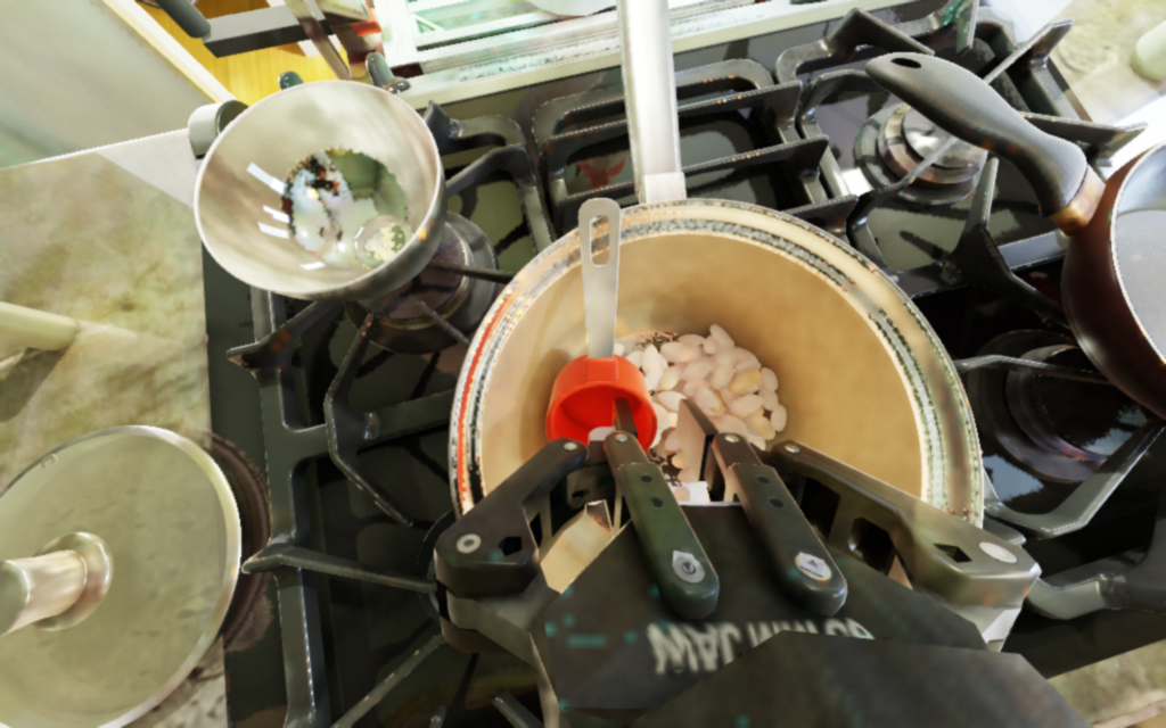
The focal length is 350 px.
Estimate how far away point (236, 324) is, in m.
0.277
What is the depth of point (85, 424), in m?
0.264
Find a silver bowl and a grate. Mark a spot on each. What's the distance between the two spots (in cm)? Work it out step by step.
Silver bowl: pixel (315, 171), depth ≈ 21.6 cm
Grate: pixel (271, 357), depth ≈ 23.2 cm
Offset across the image ≈ 12.4 cm
Depth offset = 23.2 − 21.6 = 1.6 cm
Distance = √(offset across the image² + depth offset²) = √(12.4² + 1.6²) = 12.5 cm
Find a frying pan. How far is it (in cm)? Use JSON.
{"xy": [1130, 340], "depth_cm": 18.0}
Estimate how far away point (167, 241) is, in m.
0.293
